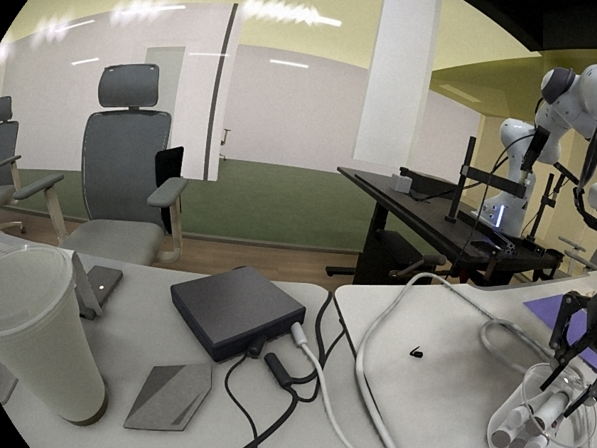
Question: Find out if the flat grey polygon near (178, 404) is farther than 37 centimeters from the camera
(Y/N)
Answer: N

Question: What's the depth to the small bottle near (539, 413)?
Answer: ~10.9 centimeters

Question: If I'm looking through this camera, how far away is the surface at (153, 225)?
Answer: ~108.1 centimeters

